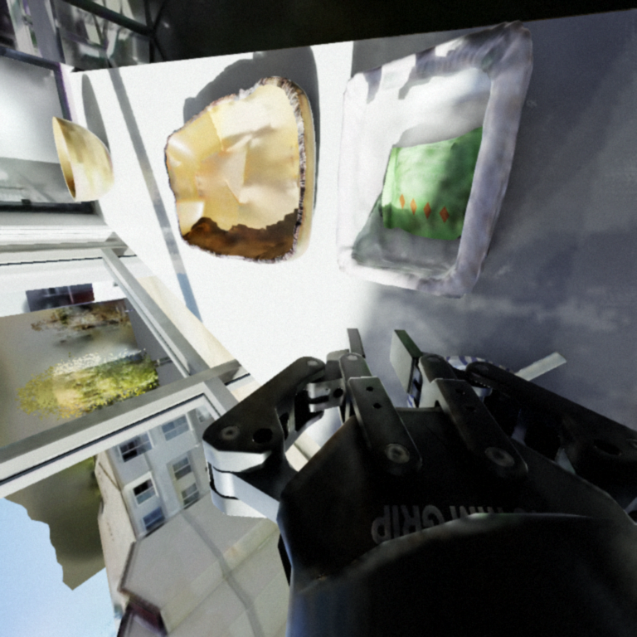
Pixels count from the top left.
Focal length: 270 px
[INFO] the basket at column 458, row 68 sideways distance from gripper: right 0.065 metres
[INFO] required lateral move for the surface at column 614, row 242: right
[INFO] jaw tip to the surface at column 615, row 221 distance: 0.229 metres
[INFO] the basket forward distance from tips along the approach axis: 0.094 metres
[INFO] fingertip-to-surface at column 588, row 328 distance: 0.220 metres
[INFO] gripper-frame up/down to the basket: up 0.176 metres
